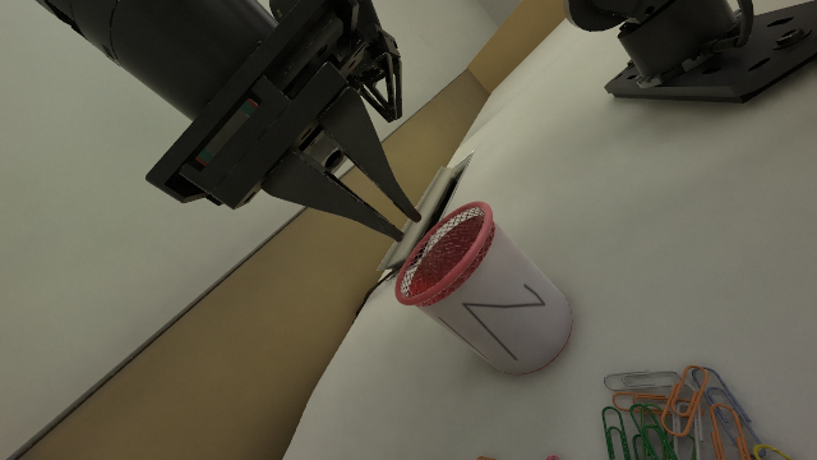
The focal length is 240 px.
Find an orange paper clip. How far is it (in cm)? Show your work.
Position in the image: (688, 412)
Endpoints: (670, 434), (698, 365)
Size in pixels = sqrt((698 - 670)^2 + (434 - 365)^2) = 74 px
Physical size ≈ 3.2 cm
Depth = focal length * physical size / size in pixels = 240 * 3.2 / 74 = 10.4 cm
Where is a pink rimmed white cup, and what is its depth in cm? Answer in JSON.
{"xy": [485, 299], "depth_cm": 14.2}
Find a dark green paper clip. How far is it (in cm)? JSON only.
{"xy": [610, 444], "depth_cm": 11.1}
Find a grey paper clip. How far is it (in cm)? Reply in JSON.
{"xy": [646, 372], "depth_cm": 11.8}
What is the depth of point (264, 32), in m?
0.090
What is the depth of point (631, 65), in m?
0.309
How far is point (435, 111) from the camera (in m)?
1.233
